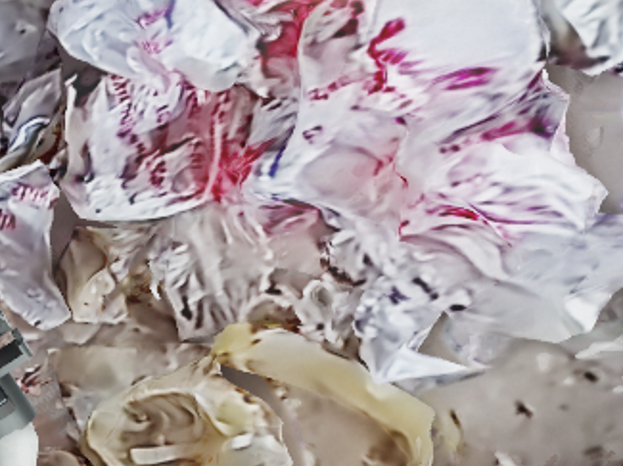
1. What's the distance from my viewpoint to the spot at pixel (229, 106), in centimeters?
Approx. 295 centimeters.
2. The spot at pixel (288, 361) is how far from the camera, in centimeters?
Approx. 284 centimeters.
3. Can you estimate how far the spot at pixel (409, 108) is from the spot at pixel (229, 106), in centimeters?
Approx. 17 centimeters.
4. Work out how far the spot at pixel (409, 108) is from the camera's viewpoint. I need it in centimeters.
Approx. 293 centimeters.
